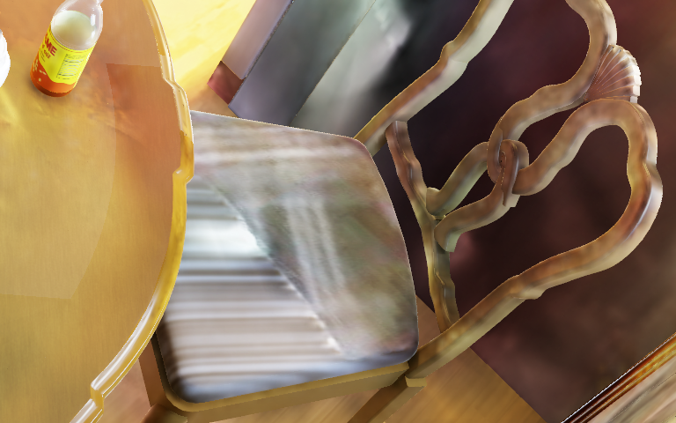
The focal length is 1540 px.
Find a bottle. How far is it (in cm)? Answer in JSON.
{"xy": [67, 56], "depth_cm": 175.4}
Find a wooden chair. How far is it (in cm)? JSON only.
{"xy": [305, 300], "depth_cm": 218.9}
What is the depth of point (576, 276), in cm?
202.0
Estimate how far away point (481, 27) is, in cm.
220.4
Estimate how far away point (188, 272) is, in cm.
213.2
